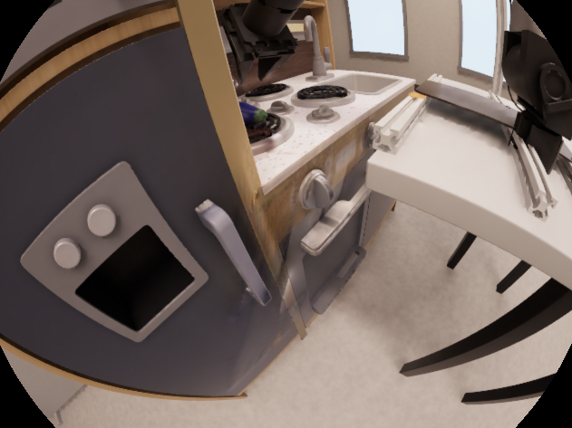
**is pixel column 165, row 350 nearer to camera compared to the oven door seen at column 317, row 271**
Yes

**Is it the case that the control knob seen at column 321, row 193 lies farther from the camera than the tap spout seen at column 313, row 37?**
No

**What's the distance from my viewpoint to pixel column 59, row 300, in mm? Spell it out.**
Eighty-six millimetres

